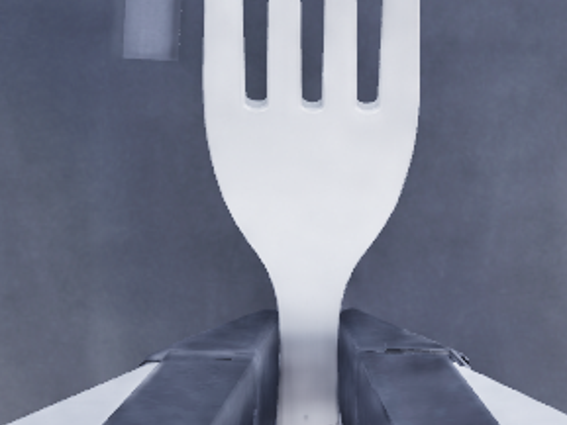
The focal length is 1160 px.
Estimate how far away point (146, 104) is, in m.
0.241
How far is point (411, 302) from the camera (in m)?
0.247
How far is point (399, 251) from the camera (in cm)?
24.6
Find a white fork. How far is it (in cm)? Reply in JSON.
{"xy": [352, 171], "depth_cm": 14.8}
